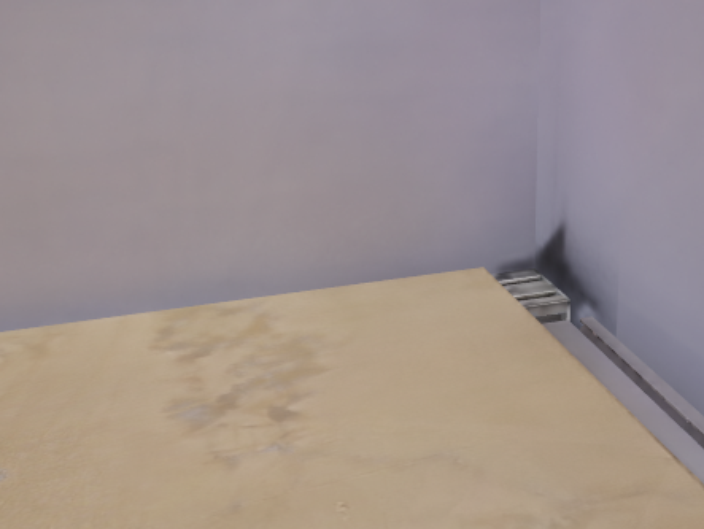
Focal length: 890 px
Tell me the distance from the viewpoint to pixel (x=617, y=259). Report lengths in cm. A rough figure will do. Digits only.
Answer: 61
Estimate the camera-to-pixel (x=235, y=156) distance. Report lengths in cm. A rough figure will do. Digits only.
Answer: 64
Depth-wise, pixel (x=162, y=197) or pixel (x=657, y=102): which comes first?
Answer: pixel (x=657, y=102)
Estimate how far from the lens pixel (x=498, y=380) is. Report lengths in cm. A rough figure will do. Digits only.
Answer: 53
